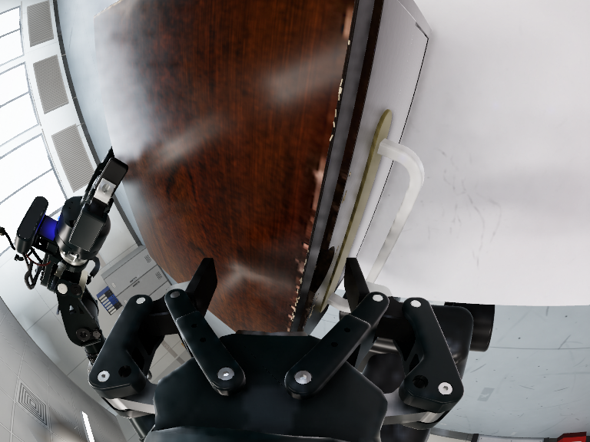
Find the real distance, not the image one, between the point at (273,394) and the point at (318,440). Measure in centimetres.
A straight line from the point at (273,394) to the point at (318,440) would be 3.5 cm long.
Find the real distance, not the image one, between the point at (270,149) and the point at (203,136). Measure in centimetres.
A straight line from the point at (270,149) to the point at (203,136) would be 4.7 cm long.
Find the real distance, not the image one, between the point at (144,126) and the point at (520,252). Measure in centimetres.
A straight line from the point at (144,126) to the point at (520,252) would be 41.6 cm long.
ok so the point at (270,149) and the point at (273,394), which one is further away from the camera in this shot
Measured from the camera, the farther of the point at (270,149) and the point at (273,394) is the point at (270,149).
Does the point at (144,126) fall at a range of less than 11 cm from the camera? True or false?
False.
